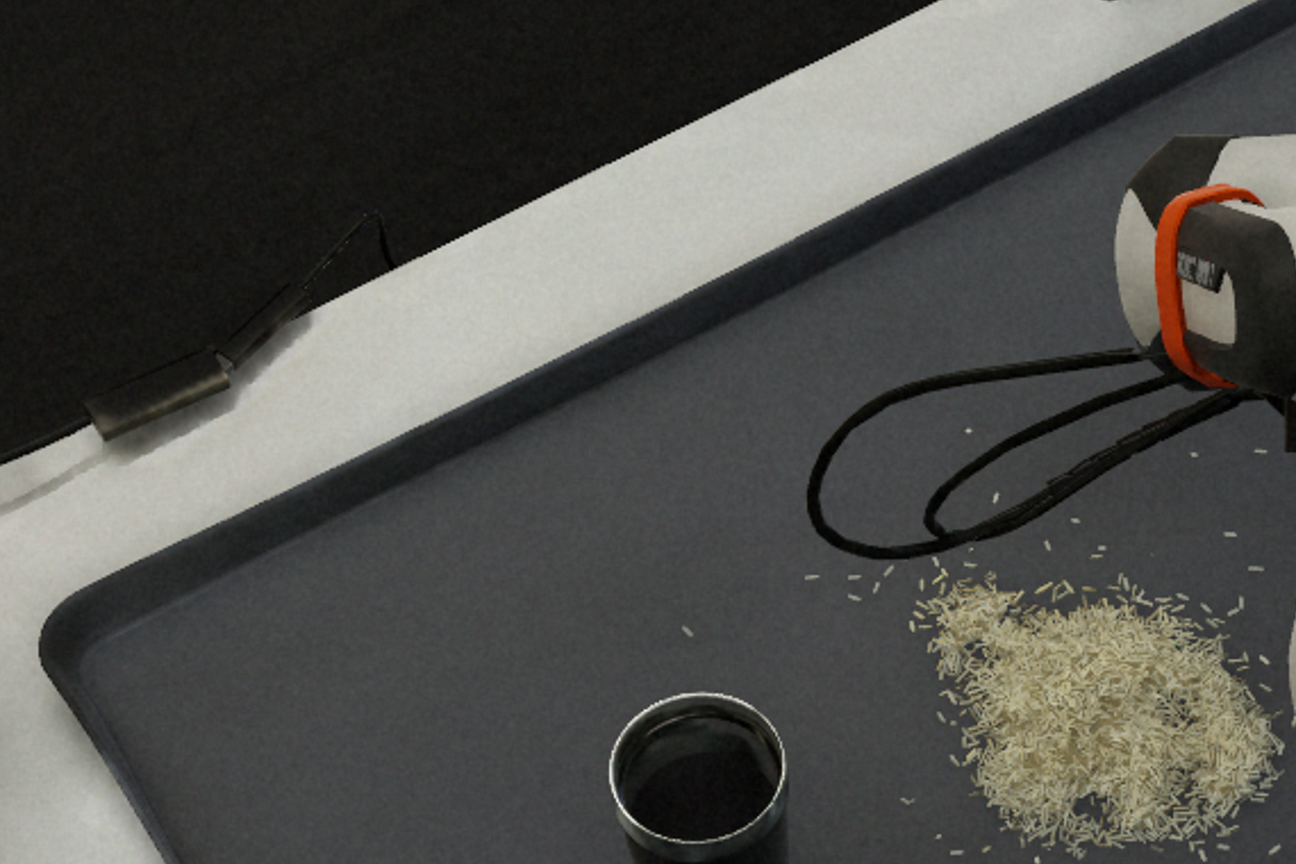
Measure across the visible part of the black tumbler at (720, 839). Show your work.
Real size ≈ 6.9 cm
Opposite edges: (627, 841), (788, 838)
Size in the image = √((788 − 627)² + (841 − 838)²) = 161 px
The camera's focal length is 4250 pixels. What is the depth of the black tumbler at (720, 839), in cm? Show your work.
Distance = focal length × real size ÷ size in the image = 4250 × 6.9 ÷ 161 = 182.1 cm
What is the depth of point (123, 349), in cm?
298.1
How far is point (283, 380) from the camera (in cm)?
204.4
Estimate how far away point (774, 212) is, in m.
2.091
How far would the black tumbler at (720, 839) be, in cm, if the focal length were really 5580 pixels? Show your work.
Distance = focal length × real size ÷ size in the image = 5580 × 6.9 ÷ 161 = 239.1 cm
